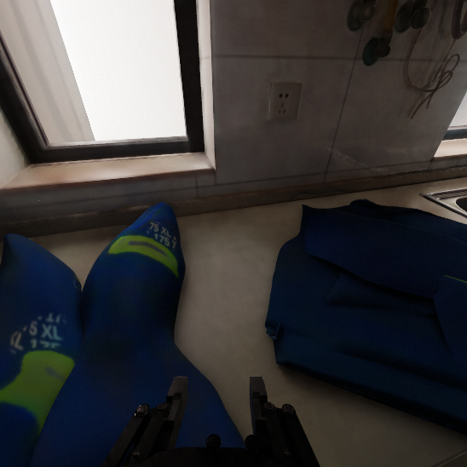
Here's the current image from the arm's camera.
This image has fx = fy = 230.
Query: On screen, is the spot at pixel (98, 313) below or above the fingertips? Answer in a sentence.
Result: The spot at pixel (98, 313) appears above the fingertips in the photo.
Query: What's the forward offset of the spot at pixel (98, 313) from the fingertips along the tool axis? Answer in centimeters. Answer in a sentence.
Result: The along-axis distance from the fingertips to the spot at pixel (98, 313) works out to 17.3 centimetres.
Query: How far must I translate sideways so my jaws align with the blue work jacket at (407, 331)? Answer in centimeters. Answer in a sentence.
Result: In the left-right direction, the blue work jacket at (407, 331) is displaced from the claw by 28.6 centimetres to the right.
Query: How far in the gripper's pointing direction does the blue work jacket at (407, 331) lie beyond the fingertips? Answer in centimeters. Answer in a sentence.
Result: Counting only the direction the gripper points, the blue work jacket at (407, 331) is ahead of the jaw tips by 21.3 centimetres.
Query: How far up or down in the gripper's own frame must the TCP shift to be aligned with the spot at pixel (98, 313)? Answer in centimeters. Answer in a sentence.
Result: The up/down move of the end effector in its own frame that lines it up with the spot at pixel (98, 313) is 1.4 centimetres down.
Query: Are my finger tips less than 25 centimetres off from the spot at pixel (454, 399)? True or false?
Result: false
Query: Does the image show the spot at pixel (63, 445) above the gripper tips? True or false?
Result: False.
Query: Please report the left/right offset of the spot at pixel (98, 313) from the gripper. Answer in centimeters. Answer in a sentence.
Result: To be in line with the spot at pixel (98, 313), the fingertips should slide 17.9 centimetres to the left.
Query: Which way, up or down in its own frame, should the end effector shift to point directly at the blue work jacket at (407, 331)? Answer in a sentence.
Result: For pointing at the blue work jacket at (407, 331), the required vertical shift in the gripper's own frame is down.
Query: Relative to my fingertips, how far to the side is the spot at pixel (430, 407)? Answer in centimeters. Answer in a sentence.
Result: The side-to-side move that centers the gripper on the spot at pixel (430, 407) is 25.4 centimetres to the right.
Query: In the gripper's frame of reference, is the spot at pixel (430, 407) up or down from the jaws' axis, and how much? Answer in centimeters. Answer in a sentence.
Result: The gripper's vertical error to the spot at pixel (430, 407), expressed in its own frame, is 11.6 centimetres down.
